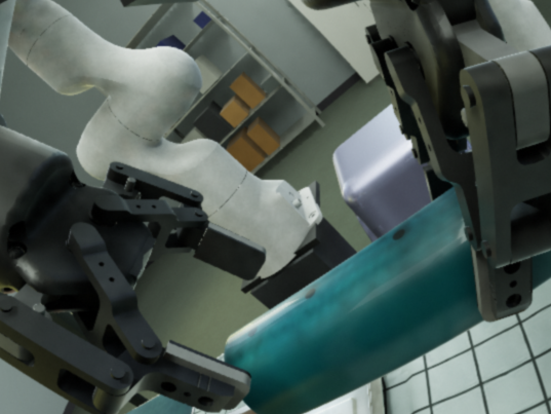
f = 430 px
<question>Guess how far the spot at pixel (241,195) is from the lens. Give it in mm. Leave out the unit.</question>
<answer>659</answer>
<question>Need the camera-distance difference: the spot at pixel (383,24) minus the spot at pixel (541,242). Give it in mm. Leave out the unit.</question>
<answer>49</answer>
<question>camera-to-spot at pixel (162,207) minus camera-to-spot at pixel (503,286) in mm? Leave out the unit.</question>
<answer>83</answer>
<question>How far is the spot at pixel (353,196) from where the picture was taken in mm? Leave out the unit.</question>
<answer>662</answer>
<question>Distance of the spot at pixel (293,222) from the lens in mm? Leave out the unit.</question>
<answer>689</answer>
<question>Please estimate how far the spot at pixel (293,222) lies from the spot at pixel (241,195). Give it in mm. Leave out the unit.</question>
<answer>97</answer>
